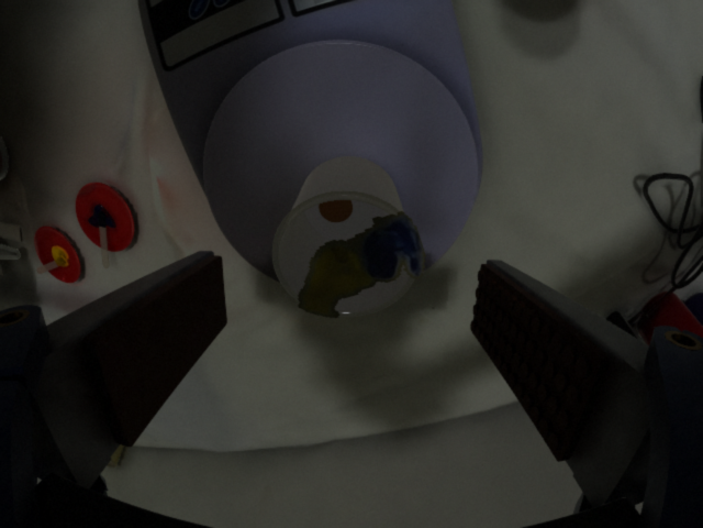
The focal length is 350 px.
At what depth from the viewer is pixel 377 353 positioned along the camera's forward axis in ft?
0.977

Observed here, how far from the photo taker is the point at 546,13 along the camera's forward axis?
142 millimetres

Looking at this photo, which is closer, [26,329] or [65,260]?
[26,329]

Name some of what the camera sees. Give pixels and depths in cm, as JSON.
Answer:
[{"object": "dark grey cable", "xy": [687, 179], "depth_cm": 16.2}, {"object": "clear plastic cup", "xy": [350, 262], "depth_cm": 12.8}, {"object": "red dish", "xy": [97, 198], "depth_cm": 21.2}, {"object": "blue tipped stirring stick", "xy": [105, 260], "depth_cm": 23.4}]

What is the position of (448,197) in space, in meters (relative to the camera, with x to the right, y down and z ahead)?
(0.050, -0.034, 0.171)

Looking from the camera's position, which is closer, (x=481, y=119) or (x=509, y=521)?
(x=481, y=119)

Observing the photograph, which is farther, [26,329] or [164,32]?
[164,32]

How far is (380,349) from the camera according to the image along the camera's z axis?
29.4 cm

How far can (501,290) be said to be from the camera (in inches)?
2.88

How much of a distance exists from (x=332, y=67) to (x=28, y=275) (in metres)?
0.370

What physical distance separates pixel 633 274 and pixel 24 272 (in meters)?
0.607

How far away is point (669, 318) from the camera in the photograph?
22.7 centimetres

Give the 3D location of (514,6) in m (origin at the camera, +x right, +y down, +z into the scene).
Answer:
(0.091, -0.144, 0.142)

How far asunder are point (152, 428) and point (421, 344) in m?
0.403

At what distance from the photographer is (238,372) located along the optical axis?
1.051ft

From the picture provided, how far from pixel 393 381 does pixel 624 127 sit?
293mm

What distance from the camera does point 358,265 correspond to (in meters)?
0.129

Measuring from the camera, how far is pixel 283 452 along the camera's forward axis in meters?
0.403
